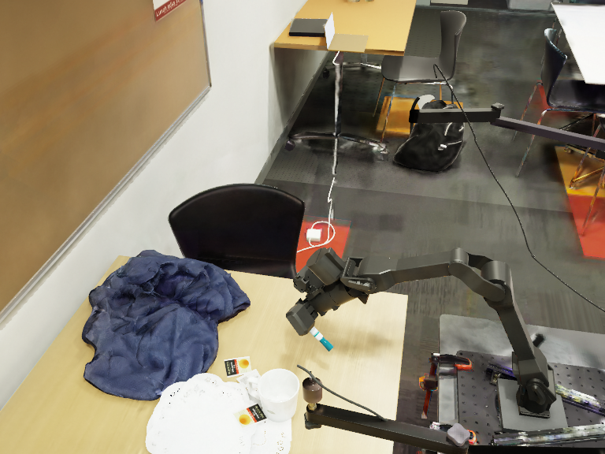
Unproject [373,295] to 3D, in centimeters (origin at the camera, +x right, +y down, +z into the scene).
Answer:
(20.7, 19.8, 168.4)

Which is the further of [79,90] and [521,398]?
[79,90]

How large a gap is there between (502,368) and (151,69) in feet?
4.71

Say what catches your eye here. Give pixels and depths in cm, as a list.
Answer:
- white mug [284, 401]: 127.5 cm
- tea packet [249, 417]: 133.2 cm
- white paper doily [276, 432]: 131.1 cm
- navy cloth [138, 352]: 144.2 cm

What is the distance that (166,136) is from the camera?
2.12m

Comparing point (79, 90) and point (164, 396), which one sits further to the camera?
point (79, 90)

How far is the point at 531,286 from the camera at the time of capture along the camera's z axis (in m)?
2.81

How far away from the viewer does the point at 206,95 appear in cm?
251.4

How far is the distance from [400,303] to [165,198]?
41.06 inches

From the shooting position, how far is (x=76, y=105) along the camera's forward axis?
1.56m

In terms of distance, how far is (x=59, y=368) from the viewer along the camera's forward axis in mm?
1466

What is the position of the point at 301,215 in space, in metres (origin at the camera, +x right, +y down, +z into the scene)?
(-0.004, -0.040, 2.048)

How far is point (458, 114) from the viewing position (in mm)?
1507

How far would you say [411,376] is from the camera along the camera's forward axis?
236.9cm

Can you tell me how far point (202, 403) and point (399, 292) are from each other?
158.6 cm

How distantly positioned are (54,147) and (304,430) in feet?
3.08

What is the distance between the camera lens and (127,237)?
196.1cm

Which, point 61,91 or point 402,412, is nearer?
point 61,91
